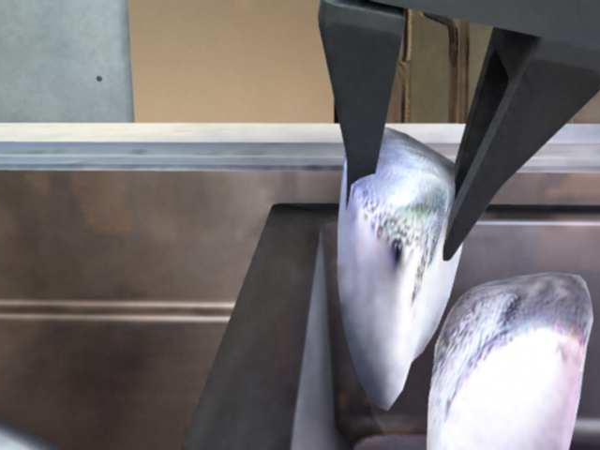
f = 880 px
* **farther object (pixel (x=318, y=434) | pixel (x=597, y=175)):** pixel (x=597, y=175)
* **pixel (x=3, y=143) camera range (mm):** 381
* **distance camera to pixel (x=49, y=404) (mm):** 358
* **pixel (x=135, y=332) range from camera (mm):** 348
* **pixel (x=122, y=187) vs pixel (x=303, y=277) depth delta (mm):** 91
